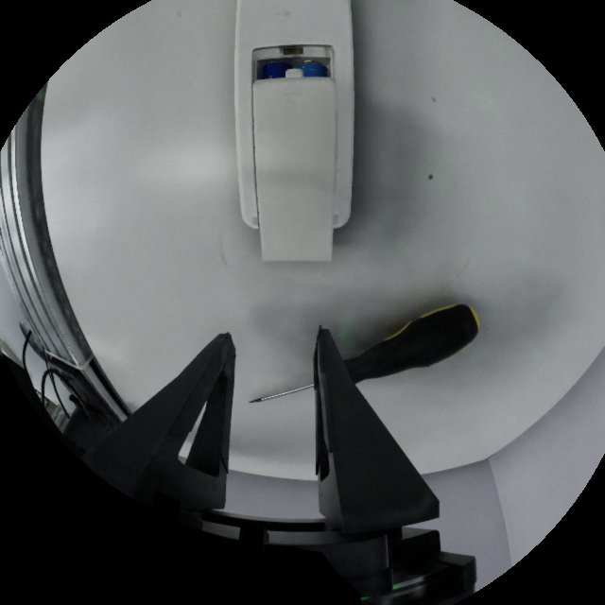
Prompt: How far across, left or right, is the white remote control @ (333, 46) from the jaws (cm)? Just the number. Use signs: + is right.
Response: 2.3

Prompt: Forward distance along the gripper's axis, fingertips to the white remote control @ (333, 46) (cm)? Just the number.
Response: 1.3

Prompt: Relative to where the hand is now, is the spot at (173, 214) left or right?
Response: left

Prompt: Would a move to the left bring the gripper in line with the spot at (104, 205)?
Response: yes

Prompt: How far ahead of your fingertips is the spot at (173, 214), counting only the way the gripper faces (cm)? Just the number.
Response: 3.0

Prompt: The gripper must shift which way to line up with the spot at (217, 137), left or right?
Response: left

